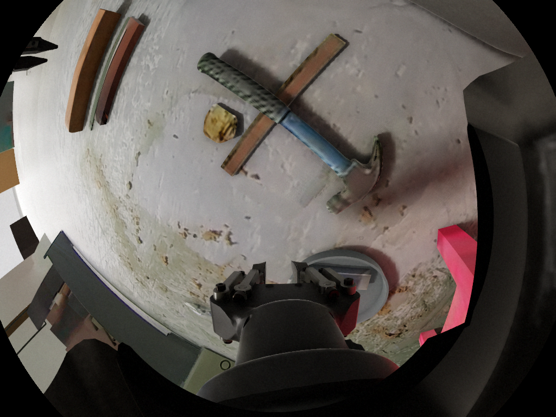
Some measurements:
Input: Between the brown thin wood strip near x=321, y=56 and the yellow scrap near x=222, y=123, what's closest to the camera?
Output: the brown thin wood strip
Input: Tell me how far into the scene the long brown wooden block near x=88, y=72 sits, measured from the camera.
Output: 24.6 cm
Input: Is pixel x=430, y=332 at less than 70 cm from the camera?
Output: yep
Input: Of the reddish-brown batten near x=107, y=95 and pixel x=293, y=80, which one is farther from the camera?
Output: the reddish-brown batten near x=107, y=95
